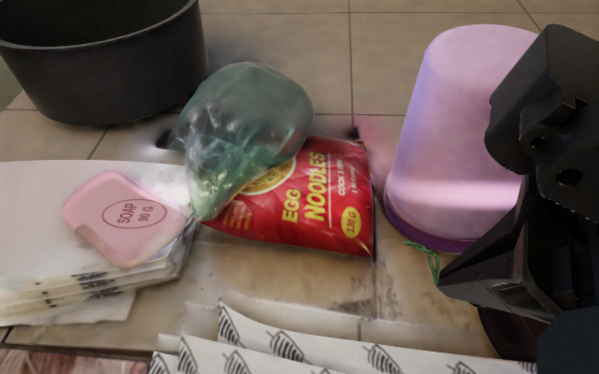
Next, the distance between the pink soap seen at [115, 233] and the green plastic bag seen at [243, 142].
Estimated: 13.2cm.

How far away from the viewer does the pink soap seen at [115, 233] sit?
Roughly 33.1cm.

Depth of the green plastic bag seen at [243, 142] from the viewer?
The green plastic bag seen at [243, 142] sits about 36.6cm away.

